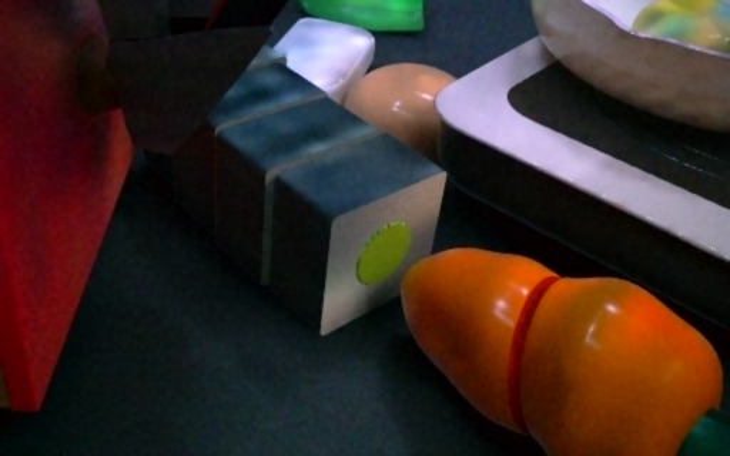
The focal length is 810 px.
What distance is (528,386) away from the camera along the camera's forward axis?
0.533 feet

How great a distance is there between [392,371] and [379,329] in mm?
14

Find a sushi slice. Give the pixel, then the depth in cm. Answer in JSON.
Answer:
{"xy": [332, 280], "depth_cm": 19.3}

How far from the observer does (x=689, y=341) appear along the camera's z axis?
156 millimetres

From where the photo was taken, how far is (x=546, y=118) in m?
0.236

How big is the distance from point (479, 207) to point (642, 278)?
0.060 m

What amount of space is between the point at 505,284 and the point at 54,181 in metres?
0.095

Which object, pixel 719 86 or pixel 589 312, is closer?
pixel 589 312

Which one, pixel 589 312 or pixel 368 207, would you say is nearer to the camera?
pixel 589 312

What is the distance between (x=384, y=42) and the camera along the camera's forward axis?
13.67 inches

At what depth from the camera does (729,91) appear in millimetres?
212

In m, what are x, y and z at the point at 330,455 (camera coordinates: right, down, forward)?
(-0.008, 0.049, 0.175)

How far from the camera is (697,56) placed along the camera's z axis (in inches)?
8.24

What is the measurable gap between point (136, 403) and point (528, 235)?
0.414 feet

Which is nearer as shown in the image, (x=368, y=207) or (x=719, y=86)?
(x=368, y=207)

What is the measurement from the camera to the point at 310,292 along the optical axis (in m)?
0.198

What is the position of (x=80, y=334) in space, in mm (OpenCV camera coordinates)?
(-68, 26, 195)

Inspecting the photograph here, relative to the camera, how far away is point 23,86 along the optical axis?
0.139 meters
